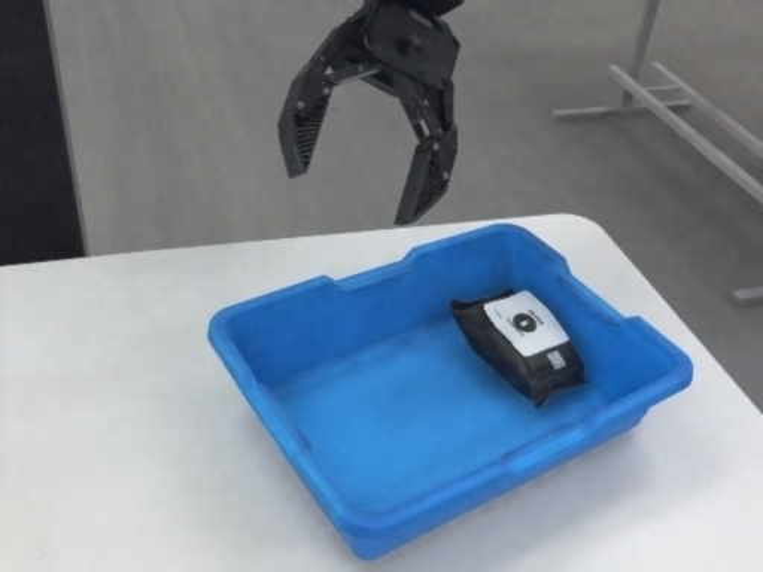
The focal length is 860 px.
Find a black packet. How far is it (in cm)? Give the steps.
Pixel: (547, 356)
Endpoints: (487, 363), (554, 316)
Span in the image = sqrt((554 - 487)^2 + (363 - 316)^2) = 82 px
True span ≈ 7.5 cm
Depth = focal length * true span / span in the image = 860 * 7.5 / 82 = 78.7 cm
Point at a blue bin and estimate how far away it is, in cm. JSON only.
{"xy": [344, 373], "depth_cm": 74.2}
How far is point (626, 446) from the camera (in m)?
0.704
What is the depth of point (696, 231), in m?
2.377
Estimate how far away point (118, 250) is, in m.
2.108
